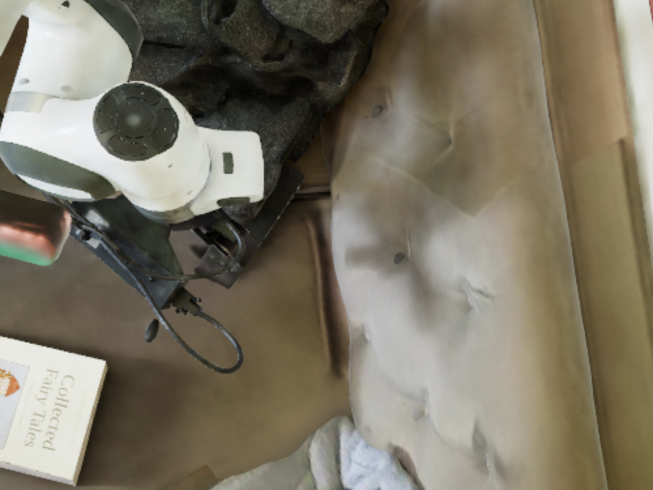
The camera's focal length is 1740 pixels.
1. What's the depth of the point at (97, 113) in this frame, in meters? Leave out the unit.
1.46
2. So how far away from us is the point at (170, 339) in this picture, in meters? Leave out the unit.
1.82
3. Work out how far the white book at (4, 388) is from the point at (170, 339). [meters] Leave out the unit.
0.18
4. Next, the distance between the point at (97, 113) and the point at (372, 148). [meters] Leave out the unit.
0.42
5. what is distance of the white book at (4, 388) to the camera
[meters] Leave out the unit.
1.76
